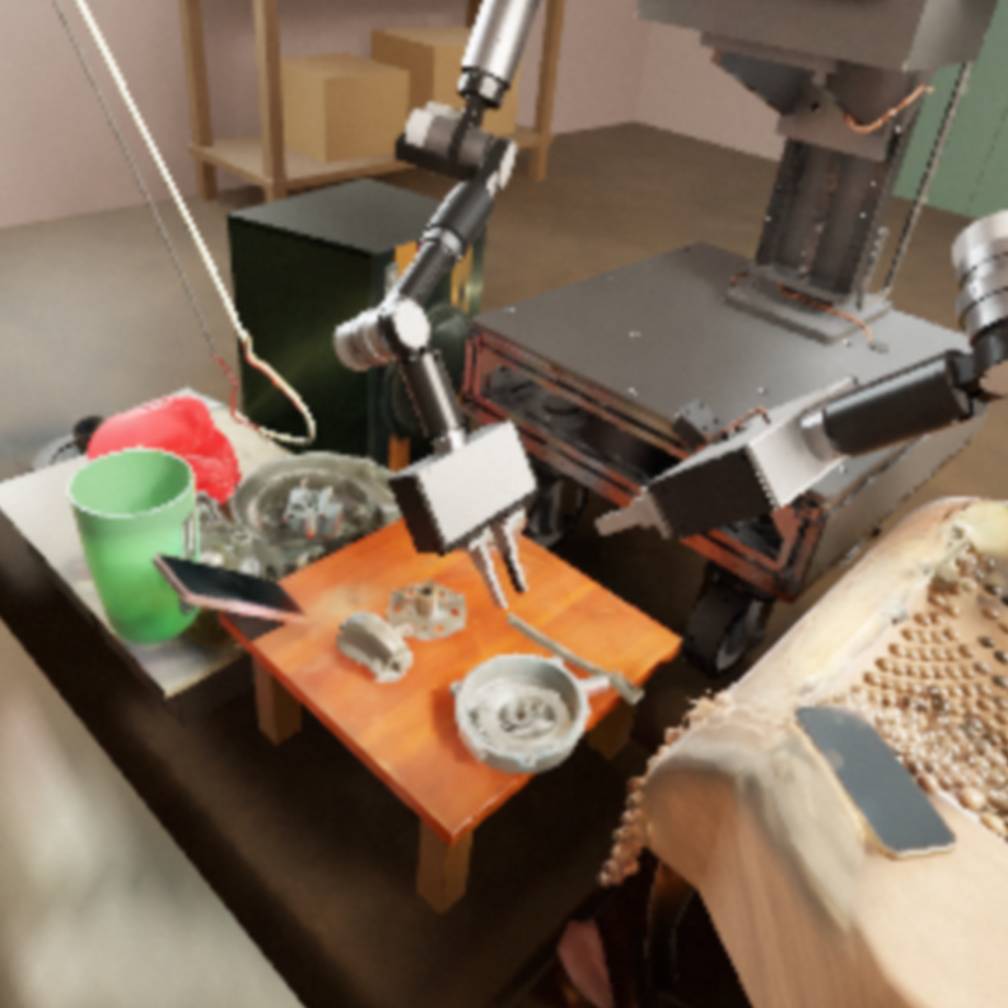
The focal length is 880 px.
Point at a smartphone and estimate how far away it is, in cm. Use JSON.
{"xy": [876, 768], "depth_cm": 57.0}
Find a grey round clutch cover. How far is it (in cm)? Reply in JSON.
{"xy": [474, 680], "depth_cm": 85.2}
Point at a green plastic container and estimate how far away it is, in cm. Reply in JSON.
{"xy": [120, 533], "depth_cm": 88.0}
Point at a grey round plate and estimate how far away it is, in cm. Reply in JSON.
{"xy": [411, 610], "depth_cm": 95.9}
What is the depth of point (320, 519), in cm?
110.8
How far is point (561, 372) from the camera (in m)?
1.04
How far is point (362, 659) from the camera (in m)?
0.88
